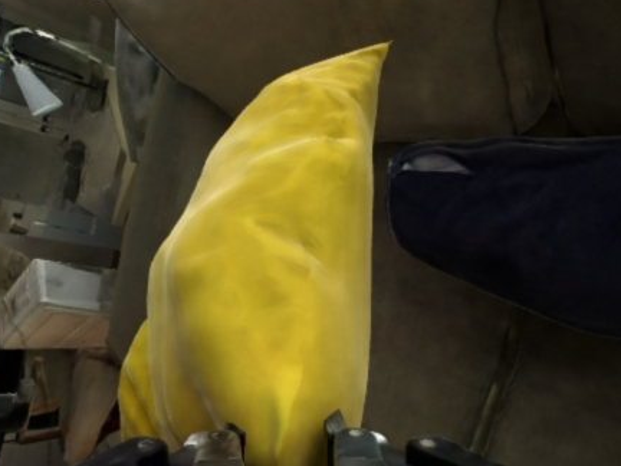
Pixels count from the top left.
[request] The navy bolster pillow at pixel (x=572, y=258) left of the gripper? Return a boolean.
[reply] False
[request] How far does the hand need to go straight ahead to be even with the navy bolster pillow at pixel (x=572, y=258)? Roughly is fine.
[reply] 24 centimeters
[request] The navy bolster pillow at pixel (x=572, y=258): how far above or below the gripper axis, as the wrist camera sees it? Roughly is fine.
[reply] 7 centimeters up
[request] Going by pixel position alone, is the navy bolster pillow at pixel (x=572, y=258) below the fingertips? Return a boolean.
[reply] False
